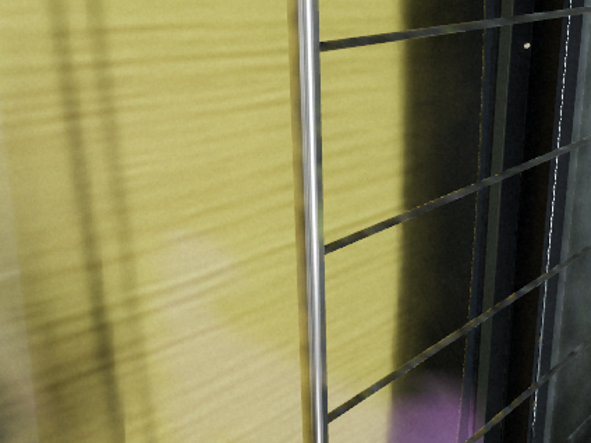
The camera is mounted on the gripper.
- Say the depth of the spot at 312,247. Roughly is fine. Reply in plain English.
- 8 cm.
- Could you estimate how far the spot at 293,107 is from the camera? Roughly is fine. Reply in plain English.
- The spot at 293,107 sits about 8 cm away.
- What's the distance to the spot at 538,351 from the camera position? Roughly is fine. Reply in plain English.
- About 20 cm.
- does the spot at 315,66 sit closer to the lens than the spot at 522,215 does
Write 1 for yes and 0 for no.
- 1
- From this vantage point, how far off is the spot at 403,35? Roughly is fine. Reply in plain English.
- Maybe 9 cm.
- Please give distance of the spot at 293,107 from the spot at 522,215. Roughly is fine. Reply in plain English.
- Close to 13 cm.
